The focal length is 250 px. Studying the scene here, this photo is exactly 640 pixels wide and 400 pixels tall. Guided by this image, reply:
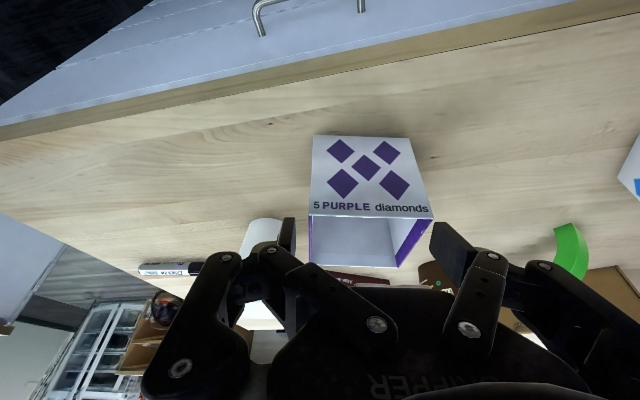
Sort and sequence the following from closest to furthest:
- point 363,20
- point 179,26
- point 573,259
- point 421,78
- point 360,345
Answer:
point 360,345, point 421,78, point 363,20, point 573,259, point 179,26

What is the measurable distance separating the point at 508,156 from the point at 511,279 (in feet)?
0.53

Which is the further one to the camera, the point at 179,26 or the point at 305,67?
the point at 179,26

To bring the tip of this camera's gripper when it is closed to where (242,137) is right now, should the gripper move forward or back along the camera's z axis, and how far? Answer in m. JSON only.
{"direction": "forward", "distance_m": 0.042}

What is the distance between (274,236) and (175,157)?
0.13 m

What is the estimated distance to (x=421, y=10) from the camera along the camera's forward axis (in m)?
0.21

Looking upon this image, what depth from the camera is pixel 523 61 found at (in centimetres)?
16.0

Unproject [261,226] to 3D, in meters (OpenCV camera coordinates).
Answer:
(-0.071, 0.032, 0.300)

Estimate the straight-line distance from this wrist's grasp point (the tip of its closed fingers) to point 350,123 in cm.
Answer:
8.3

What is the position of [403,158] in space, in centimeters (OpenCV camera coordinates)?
(6.5, -3.2, 19.2)

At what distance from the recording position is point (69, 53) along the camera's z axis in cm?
98.7

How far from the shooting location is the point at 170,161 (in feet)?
0.77

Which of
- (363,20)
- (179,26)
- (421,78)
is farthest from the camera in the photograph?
(179,26)

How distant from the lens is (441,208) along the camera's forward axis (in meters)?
0.29

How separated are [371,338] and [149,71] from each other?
12.78 inches

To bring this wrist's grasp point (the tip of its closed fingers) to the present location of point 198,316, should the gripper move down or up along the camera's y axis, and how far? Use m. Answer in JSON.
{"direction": "down", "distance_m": 0.019}

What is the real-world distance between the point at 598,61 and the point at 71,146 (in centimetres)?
40.9

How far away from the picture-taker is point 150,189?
0.27 m

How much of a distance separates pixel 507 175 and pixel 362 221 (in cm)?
14.7

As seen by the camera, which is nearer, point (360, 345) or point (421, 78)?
point (360, 345)

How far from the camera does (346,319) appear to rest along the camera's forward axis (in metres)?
0.07

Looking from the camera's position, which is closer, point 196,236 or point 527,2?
point 527,2

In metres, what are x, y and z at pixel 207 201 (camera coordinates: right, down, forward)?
(-0.129, 0.002, 0.285)

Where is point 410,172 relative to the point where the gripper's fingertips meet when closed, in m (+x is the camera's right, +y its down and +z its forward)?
(0.039, -0.037, 0.013)

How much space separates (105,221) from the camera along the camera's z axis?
0.32 meters

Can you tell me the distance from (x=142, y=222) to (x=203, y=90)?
0.22 meters

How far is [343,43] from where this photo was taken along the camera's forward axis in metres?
0.20
